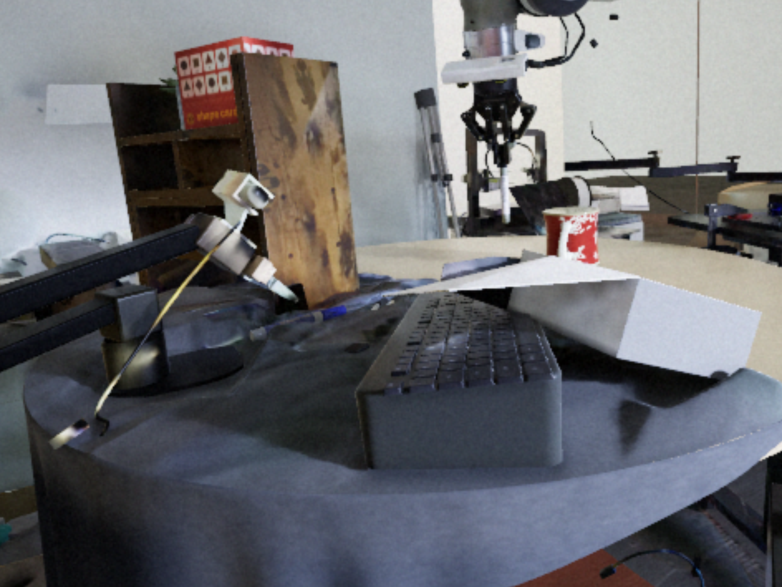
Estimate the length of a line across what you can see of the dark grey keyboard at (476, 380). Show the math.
Real span: about 13.8 cm
Edges: (363, 380), (561, 380)
Apparent span = 561 - 363 = 198 px
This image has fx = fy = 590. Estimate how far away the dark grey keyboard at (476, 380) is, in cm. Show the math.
Distance from the camera = focal length * real span / apparent span = 590 * 13.8 / 198 = 41.1 cm
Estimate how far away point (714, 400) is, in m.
0.45
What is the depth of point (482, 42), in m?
0.94
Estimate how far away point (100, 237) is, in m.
2.02
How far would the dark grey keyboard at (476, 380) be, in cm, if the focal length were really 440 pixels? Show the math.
Distance from the camera = focal length * real span / apparent span = 440 * 13.8 / 198 = 30.7 cm
